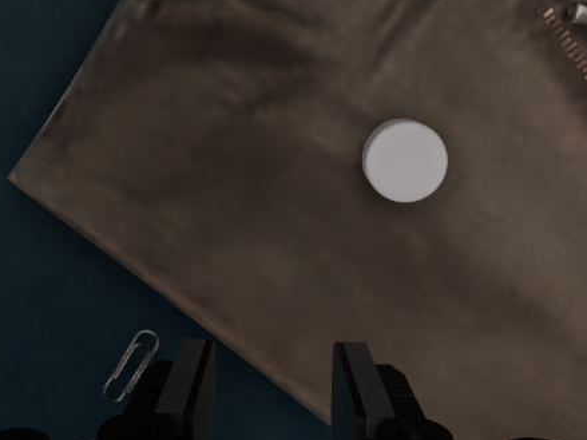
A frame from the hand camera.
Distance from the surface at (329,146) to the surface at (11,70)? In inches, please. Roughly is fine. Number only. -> 4
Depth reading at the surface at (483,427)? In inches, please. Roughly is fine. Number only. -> 8
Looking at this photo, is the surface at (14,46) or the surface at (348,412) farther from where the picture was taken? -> surface at (14,46)
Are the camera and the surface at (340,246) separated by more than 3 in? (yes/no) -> yes
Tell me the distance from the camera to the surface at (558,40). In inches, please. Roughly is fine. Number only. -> 7
